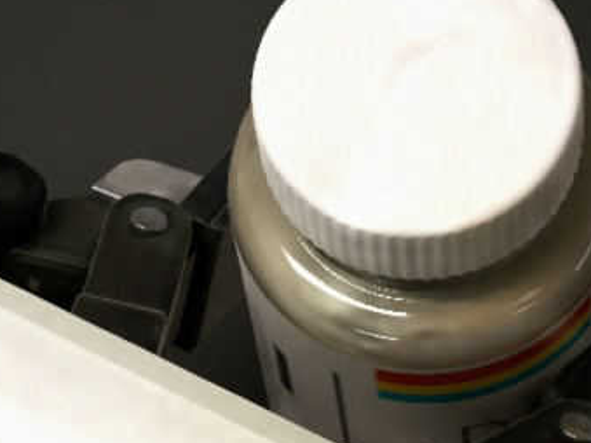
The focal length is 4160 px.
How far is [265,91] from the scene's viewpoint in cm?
49.9

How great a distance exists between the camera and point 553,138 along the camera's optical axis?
49.4 centimetres

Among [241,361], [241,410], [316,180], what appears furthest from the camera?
[241,361]

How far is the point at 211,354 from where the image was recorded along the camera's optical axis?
607mm

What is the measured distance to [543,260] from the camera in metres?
0.513

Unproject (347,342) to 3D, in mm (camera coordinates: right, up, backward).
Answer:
(6, -15, -515)

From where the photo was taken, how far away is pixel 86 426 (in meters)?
0.373

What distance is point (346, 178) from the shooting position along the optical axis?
1.619 ft

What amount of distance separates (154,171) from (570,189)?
6.2 cm

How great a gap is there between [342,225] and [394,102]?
17 millimetres

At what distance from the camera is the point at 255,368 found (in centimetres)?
60.5

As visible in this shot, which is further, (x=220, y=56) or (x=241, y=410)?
(x=220, y=56)

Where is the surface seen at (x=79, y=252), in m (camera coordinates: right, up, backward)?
(-0.028, -0.004, -0.534)

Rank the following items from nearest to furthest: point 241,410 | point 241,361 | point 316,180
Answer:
1. point 241,410
2. point 316,180
3. point 241,361

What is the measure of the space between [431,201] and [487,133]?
0.036 feet

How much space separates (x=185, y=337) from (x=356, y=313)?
0.043 metres

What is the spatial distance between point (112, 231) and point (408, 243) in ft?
0.171

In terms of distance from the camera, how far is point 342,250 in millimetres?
500

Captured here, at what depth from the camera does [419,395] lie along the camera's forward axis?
52.3cm

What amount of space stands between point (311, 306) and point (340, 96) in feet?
0.101

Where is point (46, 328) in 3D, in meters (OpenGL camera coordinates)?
(-0.023, -0.010, -0.377)
